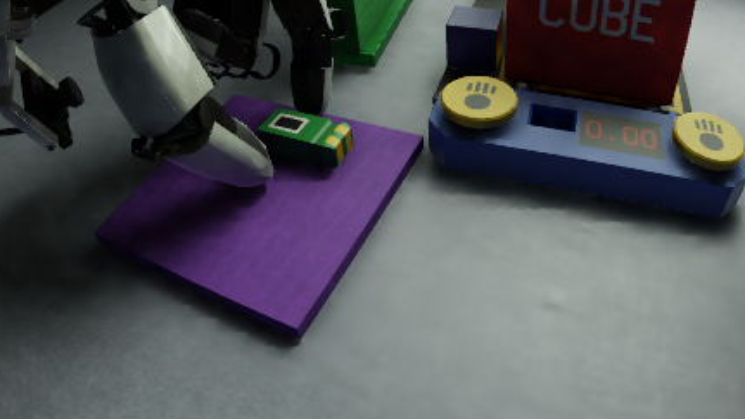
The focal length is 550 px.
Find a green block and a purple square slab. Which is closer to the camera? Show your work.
Green block: pixel (322, 144), depth ≈ 25.6 cm
Purple square slab: pixel (258, 258), depth ≈ 22.8 cm
Compare the depths: 22.8 < 25.6
Closer to the camera: purple square slab
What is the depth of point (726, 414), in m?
0.15
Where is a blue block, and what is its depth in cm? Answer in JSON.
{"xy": [467, 30], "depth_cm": 29.7}
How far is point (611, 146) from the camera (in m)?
0.23
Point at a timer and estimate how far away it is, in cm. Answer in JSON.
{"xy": [467, 132], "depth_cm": 25.0}
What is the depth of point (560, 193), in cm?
23.9
